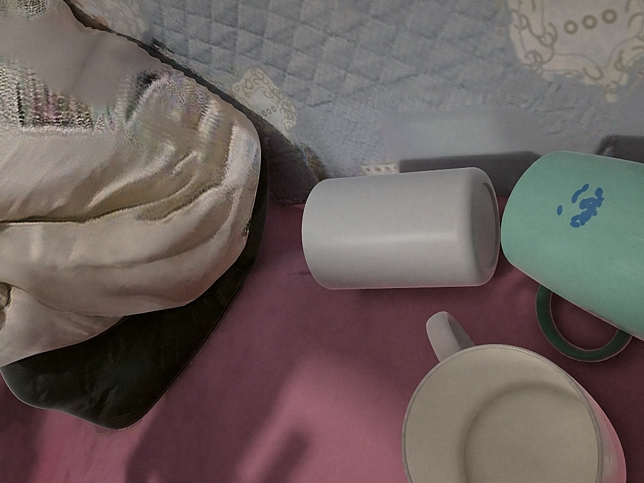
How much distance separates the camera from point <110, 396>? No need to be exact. roughly 49 centimeters
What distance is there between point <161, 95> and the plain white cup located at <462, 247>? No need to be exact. roughly 31 centimeters
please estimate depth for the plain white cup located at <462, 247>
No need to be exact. roughly 31 centimeters
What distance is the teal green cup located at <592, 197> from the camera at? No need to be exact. roughly 26 centimeters
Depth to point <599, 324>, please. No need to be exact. roughly 30 centimeters
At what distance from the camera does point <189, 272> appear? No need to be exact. roughly 44 centimeters
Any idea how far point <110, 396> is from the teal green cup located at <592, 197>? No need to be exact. roughly 43 centimeters
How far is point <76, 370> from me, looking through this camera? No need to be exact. roughly 47 centimeters
